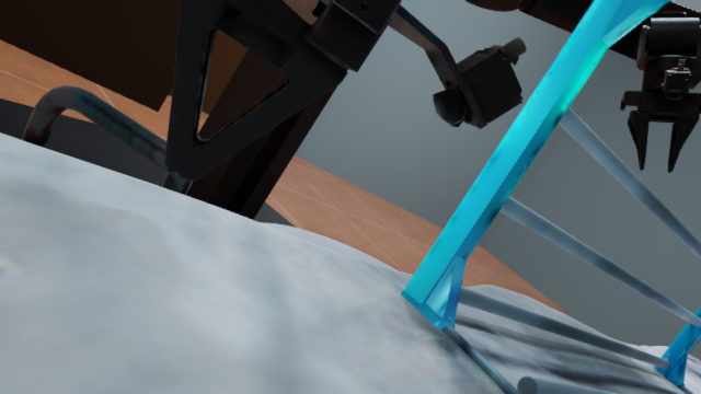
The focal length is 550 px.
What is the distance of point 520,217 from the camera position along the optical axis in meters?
0.38

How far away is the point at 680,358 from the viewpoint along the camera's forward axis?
73.7cm

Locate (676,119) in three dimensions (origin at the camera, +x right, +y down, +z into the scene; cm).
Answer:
(44.7, -10.6, 75.8)

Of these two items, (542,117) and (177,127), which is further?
(542,117)

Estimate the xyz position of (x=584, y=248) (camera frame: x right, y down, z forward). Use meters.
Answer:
(0.190, 0.042, 0.449)

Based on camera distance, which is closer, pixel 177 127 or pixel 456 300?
pixel 177 127

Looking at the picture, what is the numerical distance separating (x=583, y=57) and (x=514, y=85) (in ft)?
0.40

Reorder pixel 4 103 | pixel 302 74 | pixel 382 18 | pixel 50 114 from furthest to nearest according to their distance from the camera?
pixel 4 103 → pixel 50 114 → pixel 302 74 → pixel 382 18

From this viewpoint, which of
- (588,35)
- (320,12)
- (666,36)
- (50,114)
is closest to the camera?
(320,12)

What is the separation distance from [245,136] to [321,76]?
41mm

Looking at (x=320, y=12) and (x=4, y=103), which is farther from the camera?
(x=4, y=103)

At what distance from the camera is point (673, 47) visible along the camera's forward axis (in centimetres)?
73.7

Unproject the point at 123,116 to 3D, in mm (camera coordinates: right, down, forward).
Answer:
(-181, -64, 440)

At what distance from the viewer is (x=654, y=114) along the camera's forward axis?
74.4 centimetres

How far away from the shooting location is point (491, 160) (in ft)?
1.15

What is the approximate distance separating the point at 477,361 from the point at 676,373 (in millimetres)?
569

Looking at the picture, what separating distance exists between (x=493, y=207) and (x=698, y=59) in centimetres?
55.4

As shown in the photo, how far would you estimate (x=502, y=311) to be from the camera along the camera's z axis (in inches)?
16.62

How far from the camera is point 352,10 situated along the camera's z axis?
0.18m

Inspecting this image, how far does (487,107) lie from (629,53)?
956 mm

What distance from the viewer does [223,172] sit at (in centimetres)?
82.4

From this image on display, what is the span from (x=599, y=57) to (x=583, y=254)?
181 mm

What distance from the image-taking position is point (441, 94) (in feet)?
0.79
